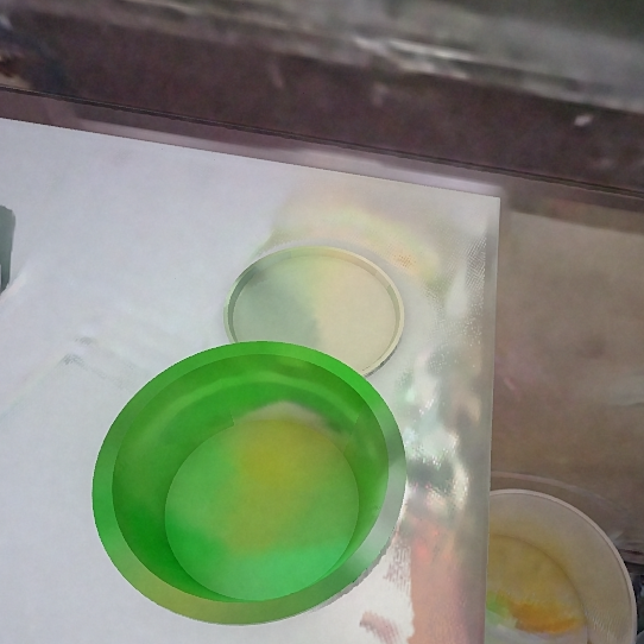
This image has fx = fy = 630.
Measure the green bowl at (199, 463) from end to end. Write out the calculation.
True span ≈ 15.1 cm
Edges: (107, 554), (391, 412)
Span in the image = √((391 - 107)² + (554 - 412)²) = 318 px
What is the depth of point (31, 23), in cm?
46.9
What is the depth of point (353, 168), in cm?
54.4
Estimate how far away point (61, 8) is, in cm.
45.7
